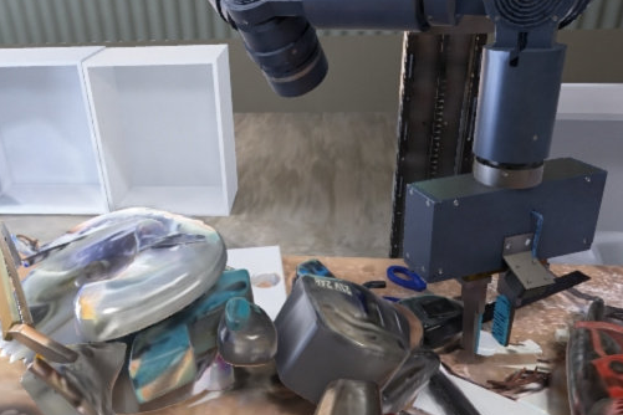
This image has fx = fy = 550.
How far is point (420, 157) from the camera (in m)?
1.119
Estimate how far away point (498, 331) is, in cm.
52.5
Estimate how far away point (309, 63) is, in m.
0.620
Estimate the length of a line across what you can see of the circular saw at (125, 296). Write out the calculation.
Physical size ≈ 19.1 cm
Endpoints: (10, 361), (224, 242)
Size in pixels = √((224 - 10)² + (361 - 242)²) = 245 px
